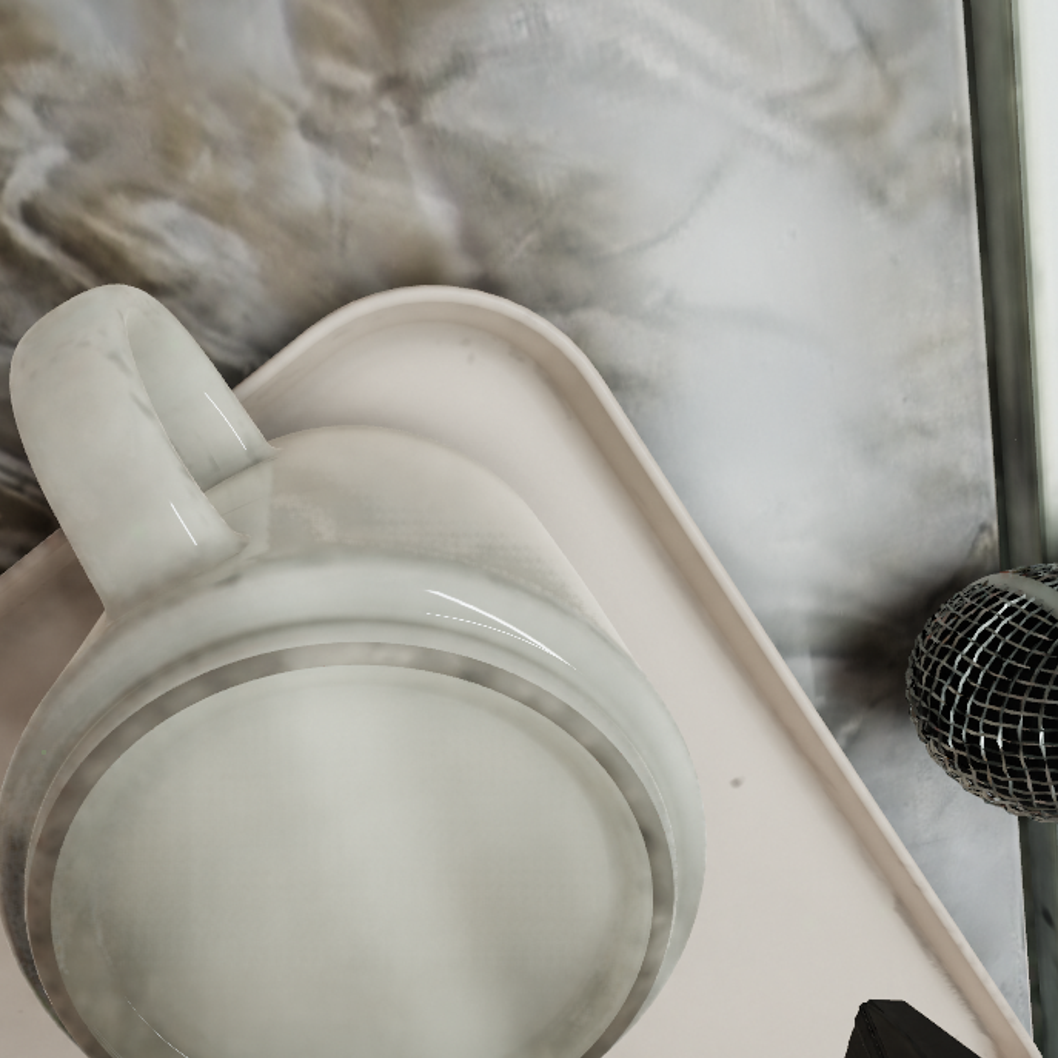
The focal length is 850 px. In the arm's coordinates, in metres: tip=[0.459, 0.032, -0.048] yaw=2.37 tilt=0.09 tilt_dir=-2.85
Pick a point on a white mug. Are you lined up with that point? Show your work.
White mug: at (475, 830)
Spot straight below the gripper: (413, 969)
Gap right in the picture ≈ 0.007 m
Gap up in the picture ≈ 0.020 m
Picture right, in the arm's axes = (cos(yaw), sin(yaw)) = (cos(2.37), sin(2.37)) = (-0.717, 0.697)
Picture up, in the arm's axes = (-sin(yaw), cos(yaw)) = (-0.697, -0.717)
Move = gap right * picture right + gap up * picture up = 0.007 * (-0.717, 0.697) + 0.020 * (-0.697, -0.717) = (-0.019, -0.009) m
New position = tip + move = (0.459, 0.032) + (-0.019, -0.009) = (0.440, 0.023) m
Length of the move = sqrt((-0.019)^2 + (-0.009)^2) = 0.021 m
Lined up (within 0.02 m)? 0.021 >= 0.02, so no
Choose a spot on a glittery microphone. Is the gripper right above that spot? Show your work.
Glittery microphone: at (1054, 719)
Spot straight below the gripper: (413, 969)
Gap right in the picture ≈ 0.110 m
Gap up in the picture ≈ 0.006 m
Picture right, in the arm's axes = (cos(yaw), sin(yaw)) = (cos(2.37), sin(2.37)) = (-0.717, 0.697)
Picture up, in the arm's axes = (-sin(yaw), cos(yaw)) = (-0.697, -0.717)
Move = gap right * picture right + gap up * picture up = 0.110 * (-0.717, 0.697) + 0.006 * (-0.697, -0.717) = (-0.083, 0.072) m
New position = tip + move = (0.459, 0.032) + (-0.083, 0.072) = (0.376, 0.104) m
Length of the move = sqrt((-0.083)^2 + 0.072^2) = 0.110 m
Lined up (within 0.02 m)? 0.110 >= 0.02, so no
